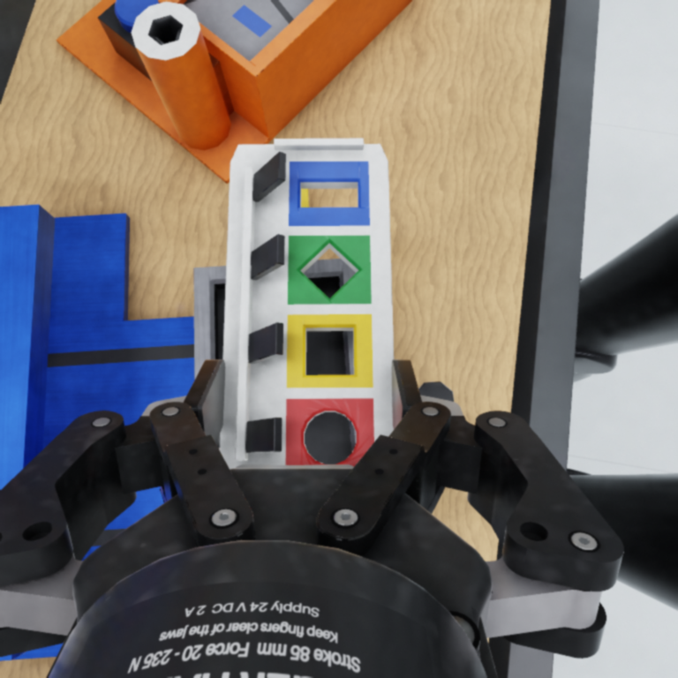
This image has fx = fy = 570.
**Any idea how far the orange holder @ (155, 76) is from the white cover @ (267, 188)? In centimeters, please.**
14.0 centimetres.

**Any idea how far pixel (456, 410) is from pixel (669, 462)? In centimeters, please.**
122.5 centimetres.

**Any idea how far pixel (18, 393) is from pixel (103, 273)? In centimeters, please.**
14.8 centimetres.

